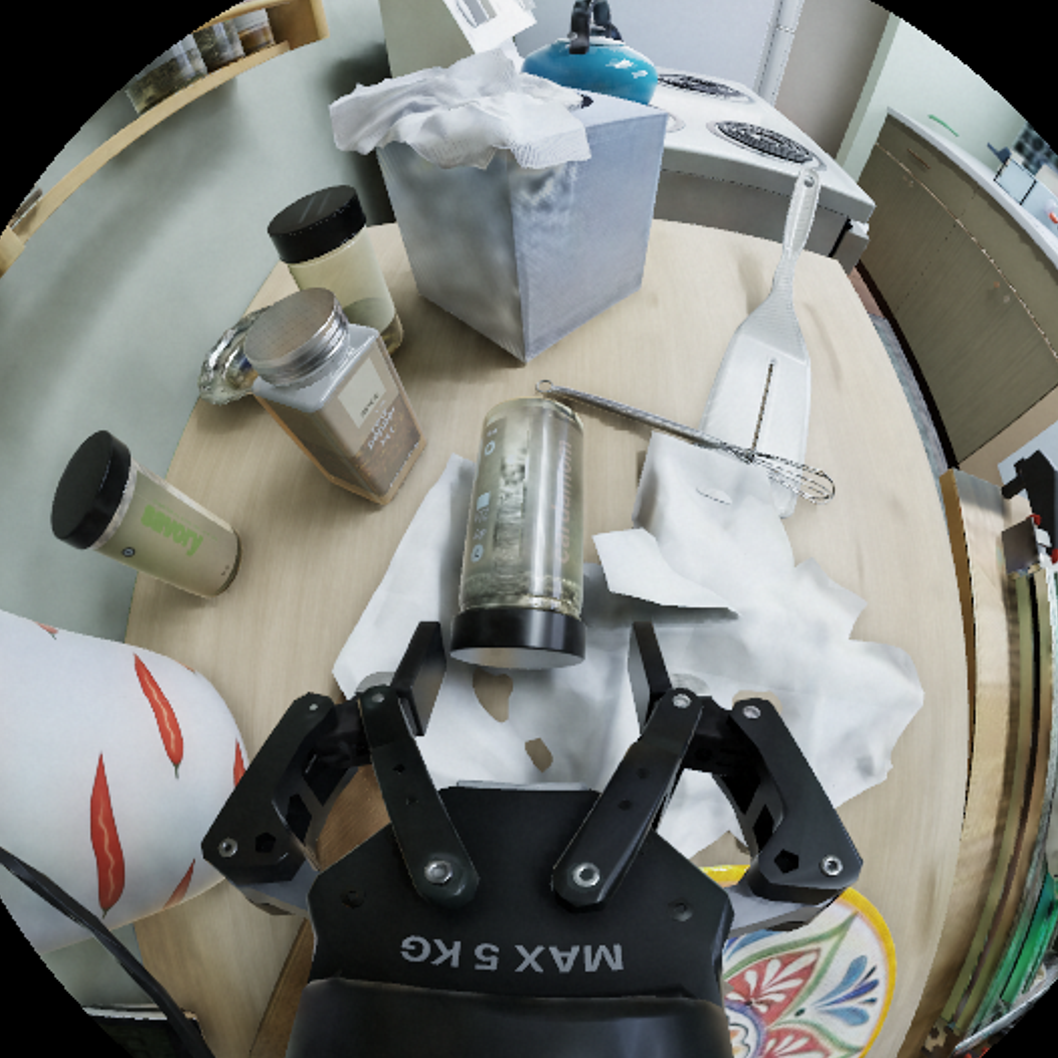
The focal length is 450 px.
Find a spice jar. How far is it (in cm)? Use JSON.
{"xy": [499, 558], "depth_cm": 15.3}
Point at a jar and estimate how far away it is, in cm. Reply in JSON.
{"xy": [188, 546], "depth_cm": 16.2}
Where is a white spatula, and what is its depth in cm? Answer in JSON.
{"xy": [731, 405], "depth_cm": 23.1}
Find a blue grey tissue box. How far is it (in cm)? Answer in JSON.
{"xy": [471, 161], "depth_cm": 12.0}
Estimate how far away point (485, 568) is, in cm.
15.4
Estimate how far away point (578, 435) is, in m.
0.186
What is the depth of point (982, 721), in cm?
22.5
